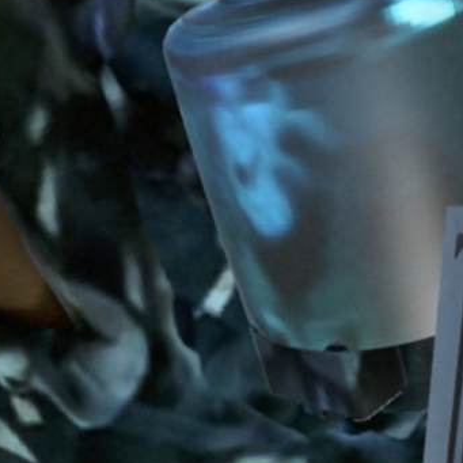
- Looking down from my wrist, is point (60,65) off to my left?
- Yep
- What is the separation between the fingertips and the grey motor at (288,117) (centimeters)?
- 11.0 cm
